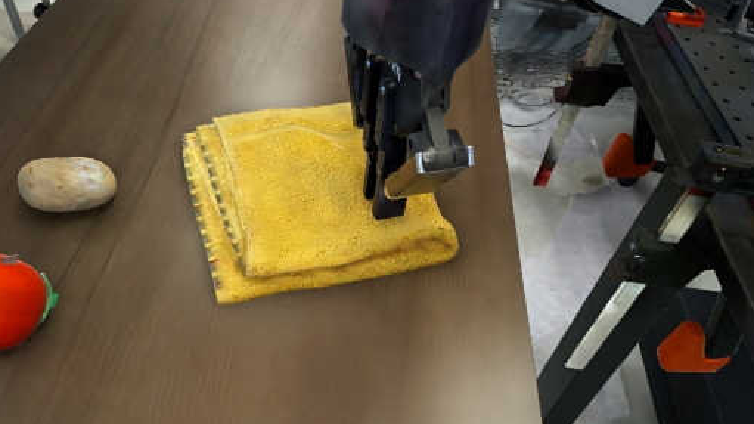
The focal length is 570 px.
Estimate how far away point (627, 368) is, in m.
1.248
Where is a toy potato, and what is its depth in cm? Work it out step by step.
Position in the image: (43, 188)
Edges: (65, 158), (68, 211)
Span in the image = √((68 - 65)² + (211 - 158)²) = 53 px
True span ≈ 3.5 cm
Depth = focal length × true span / span in the image = 570 × 3.5 / 53 = 37.6 cm
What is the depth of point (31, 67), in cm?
49.7
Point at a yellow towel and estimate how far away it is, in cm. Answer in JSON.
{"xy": [288, 195], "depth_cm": 41.6}
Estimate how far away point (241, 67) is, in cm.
54.0
